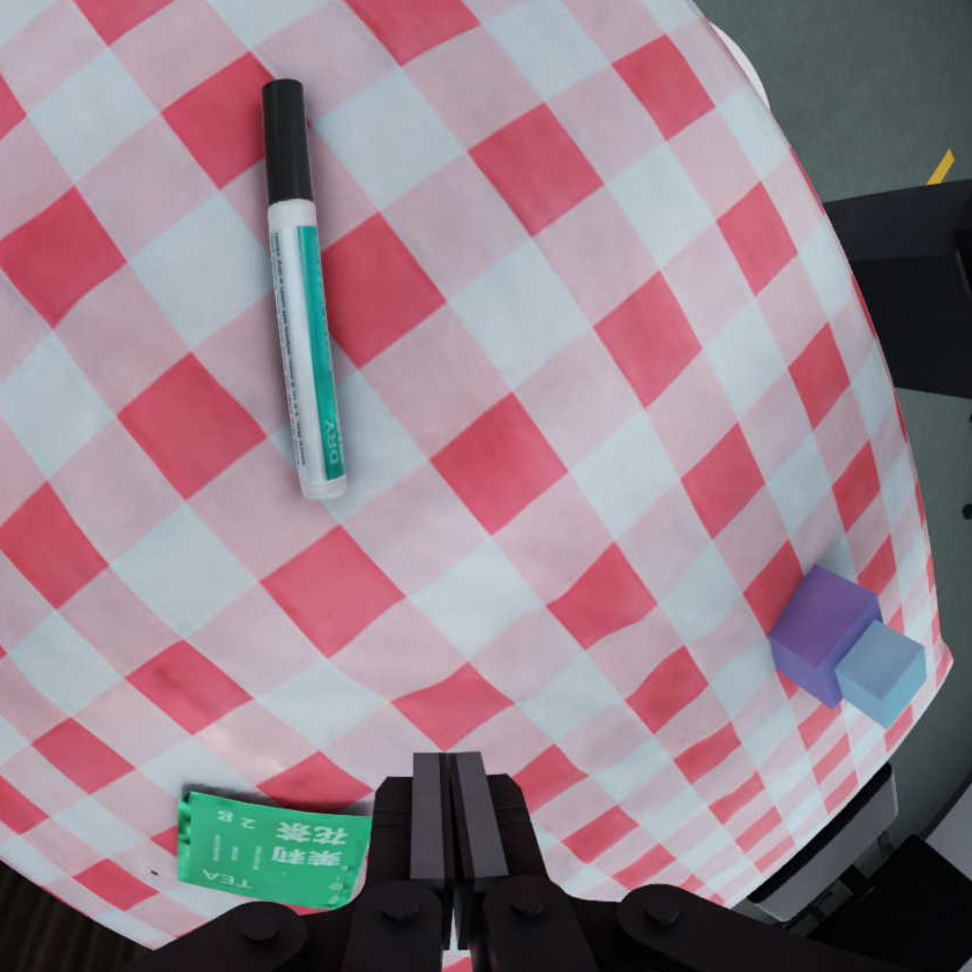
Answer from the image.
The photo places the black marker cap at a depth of 16.9 cm.
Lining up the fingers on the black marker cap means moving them 4.4 cm left and 15.0 cm up.
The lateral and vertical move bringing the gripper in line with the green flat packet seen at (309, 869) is 5.9 cm left and 16.0 cm down.
